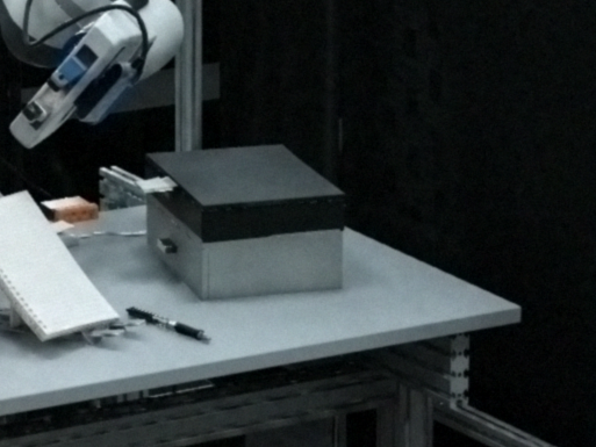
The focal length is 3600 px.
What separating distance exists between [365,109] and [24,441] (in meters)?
0.743

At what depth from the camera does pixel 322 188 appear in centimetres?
423.2

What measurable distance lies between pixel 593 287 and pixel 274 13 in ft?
3.389

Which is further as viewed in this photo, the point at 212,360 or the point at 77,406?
the point at 77,406

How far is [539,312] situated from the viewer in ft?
14.136

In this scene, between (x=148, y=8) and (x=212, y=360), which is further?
(x=148, y=8)

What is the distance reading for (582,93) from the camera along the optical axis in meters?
4.129

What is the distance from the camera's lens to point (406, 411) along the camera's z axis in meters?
4.400

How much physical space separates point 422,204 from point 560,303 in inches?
12.36

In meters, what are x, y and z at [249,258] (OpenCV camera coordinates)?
(-0.057, 0.041, 4.193)

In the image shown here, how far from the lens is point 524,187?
4.281m

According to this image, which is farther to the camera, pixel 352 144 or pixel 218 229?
pixel 352 144

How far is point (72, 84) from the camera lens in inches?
162.88

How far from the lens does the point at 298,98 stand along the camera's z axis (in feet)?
16.593

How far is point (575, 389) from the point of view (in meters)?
4.268

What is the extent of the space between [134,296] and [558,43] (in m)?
0.574

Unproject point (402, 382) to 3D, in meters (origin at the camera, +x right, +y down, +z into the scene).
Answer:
(0.124, 0.189, 4.282)

